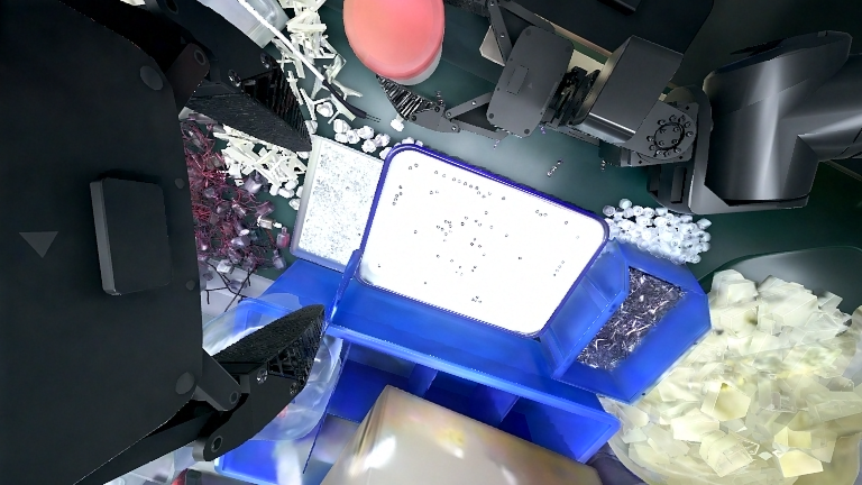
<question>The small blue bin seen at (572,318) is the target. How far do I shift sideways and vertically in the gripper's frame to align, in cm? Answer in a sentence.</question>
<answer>The in-plane displacement from the gripper axis to the small blue bin seen at (572,318) amounts to 25.0 cm to the right and 13.0 cm down.</answer>
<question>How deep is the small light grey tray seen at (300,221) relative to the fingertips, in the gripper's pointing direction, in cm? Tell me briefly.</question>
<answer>18.3 cm in the pointing direction.</answer>
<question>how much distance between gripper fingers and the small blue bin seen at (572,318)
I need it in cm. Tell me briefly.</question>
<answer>36.2 cm.</answer>
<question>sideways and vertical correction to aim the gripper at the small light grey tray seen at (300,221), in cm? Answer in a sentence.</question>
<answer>Move the gripper 12.1 cm to the left and 0.5 cm up.</answer>
